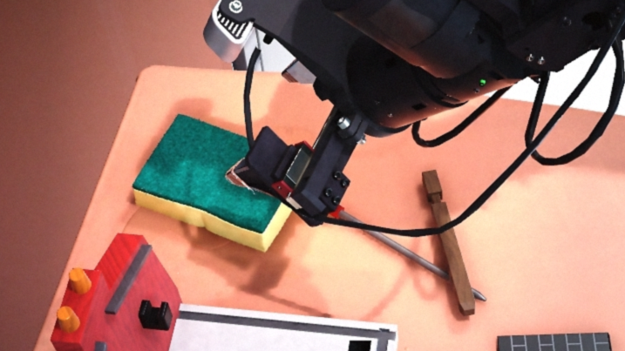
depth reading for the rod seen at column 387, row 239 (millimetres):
793
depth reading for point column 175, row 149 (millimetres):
826
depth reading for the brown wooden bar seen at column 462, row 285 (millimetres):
756
